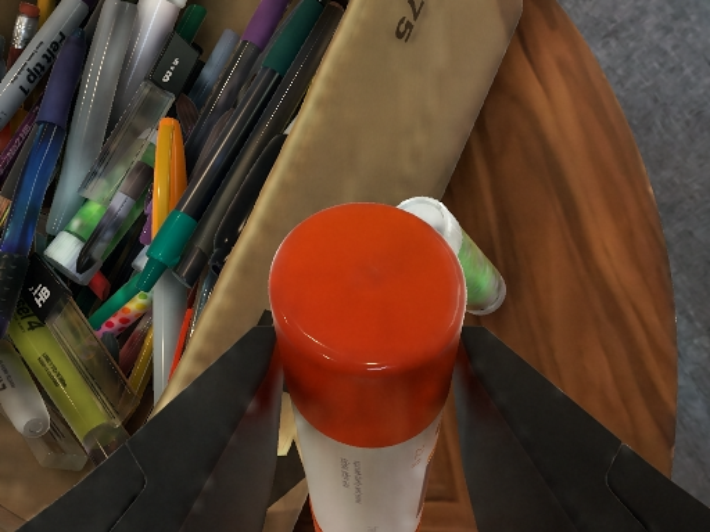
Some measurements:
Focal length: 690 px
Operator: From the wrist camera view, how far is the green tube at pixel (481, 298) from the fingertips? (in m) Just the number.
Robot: 0.126
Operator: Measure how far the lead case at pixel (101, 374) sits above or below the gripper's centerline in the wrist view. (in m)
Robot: down by 0.084
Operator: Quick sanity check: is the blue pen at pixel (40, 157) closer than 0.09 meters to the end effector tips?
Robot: no
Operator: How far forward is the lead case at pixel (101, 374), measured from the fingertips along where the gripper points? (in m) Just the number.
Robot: 0.105
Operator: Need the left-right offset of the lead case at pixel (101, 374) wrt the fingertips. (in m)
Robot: left by 0.088
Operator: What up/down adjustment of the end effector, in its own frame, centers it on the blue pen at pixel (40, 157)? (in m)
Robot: down by 0.027
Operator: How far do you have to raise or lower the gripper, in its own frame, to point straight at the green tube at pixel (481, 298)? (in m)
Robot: down by 0.054
